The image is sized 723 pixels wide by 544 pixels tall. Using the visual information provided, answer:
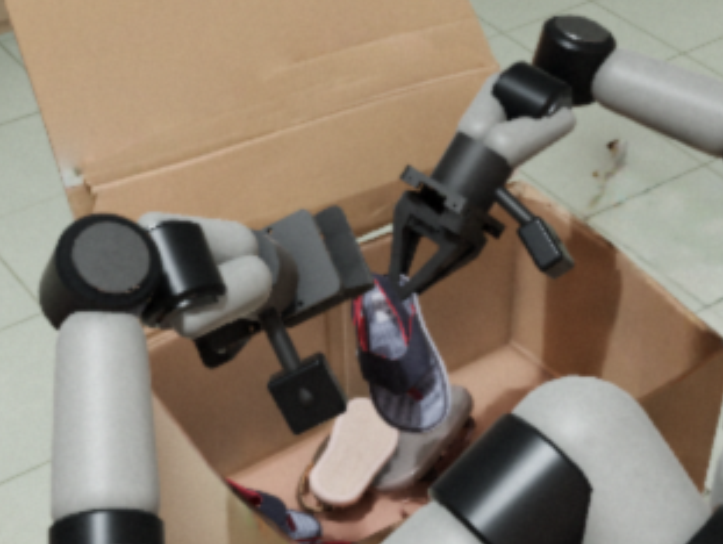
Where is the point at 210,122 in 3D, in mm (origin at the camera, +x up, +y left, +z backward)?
(137, 138, -1355)

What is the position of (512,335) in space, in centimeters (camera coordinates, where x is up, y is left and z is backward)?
(-7.0, -16.6, -163.6)

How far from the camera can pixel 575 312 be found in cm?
152.6

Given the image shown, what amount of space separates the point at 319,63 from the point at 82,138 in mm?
237

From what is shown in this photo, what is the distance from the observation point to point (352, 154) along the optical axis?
1.40m

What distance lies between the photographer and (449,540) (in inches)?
29.82

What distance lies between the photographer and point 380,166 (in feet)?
4.64

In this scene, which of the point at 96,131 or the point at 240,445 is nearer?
the point at 96,131

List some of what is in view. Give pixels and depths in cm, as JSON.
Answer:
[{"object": "sandal", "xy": [352, 468], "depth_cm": 142.9}]

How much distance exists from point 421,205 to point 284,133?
22.9cm

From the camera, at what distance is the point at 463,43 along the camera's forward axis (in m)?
1.46

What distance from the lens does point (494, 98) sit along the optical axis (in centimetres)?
121.9

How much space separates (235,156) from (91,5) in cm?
18.6

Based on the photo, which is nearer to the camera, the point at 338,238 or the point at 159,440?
the point at 338,238

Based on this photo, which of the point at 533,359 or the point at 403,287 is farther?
the point at 533,359

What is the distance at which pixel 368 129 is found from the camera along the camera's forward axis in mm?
1407

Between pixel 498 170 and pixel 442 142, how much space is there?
25.4cm

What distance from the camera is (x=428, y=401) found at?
118.9cm
